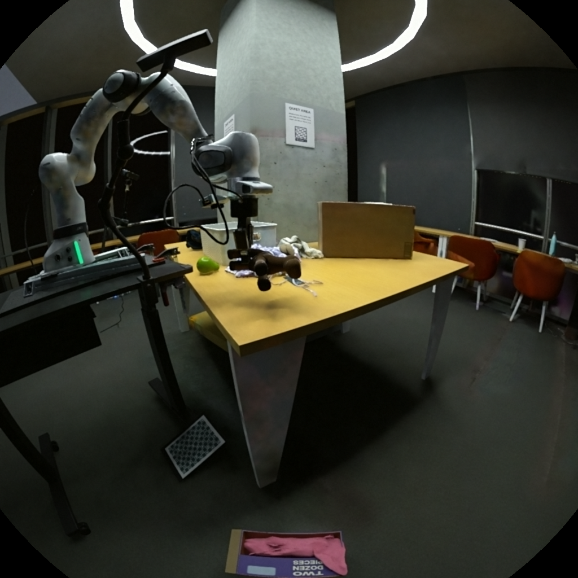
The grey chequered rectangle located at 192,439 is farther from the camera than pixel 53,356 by 46.6 centimeters.
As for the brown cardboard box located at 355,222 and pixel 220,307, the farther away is the brown cardboard box located at 355,222.
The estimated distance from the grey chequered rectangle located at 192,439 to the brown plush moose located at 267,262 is 87.6 centimeters.
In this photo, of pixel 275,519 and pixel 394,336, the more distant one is pixel 394,336.
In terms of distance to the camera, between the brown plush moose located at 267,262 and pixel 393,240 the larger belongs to pixel 393,240.
